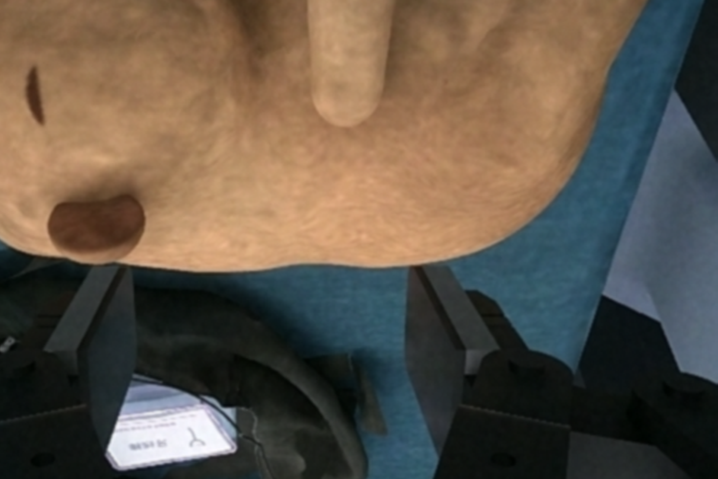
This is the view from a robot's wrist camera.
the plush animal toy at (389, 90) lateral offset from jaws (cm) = 3.2 to the right
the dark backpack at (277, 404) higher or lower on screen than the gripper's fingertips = lower
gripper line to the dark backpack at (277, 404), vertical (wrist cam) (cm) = 20.0 down
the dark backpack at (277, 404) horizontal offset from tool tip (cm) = 0.7 to the right
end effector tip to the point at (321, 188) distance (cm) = 8.4
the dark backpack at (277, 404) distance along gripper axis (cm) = 29.9
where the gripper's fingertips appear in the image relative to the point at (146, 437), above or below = above
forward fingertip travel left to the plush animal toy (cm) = 7.4
